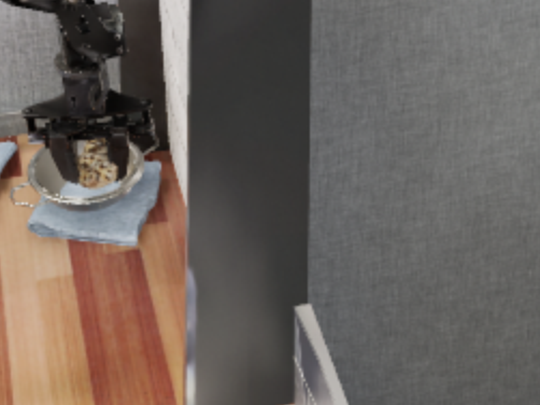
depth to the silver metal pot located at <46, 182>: 1.13 m.
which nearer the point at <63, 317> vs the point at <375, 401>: The point at <63, 317>.
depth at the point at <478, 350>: 1.57 m.
